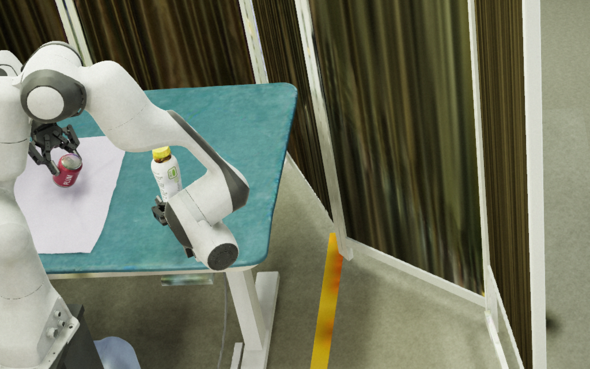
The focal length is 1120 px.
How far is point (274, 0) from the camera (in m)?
3.235
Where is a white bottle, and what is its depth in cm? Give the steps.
Pixel: (170, 185)
Opposite edges: (156, 180), (180, 171)
Size in the image = √((180 - 156)² + (180 - 171)²) = 26 px
Real size ≈ 6.0 cm
Depth = focal length · real size / size in the image = 1120 · 6.0 / 26 = 258.5 cm
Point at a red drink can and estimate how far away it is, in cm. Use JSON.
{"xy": [74, 166], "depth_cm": 277.5}
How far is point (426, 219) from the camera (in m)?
3.151
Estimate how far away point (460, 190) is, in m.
2.976
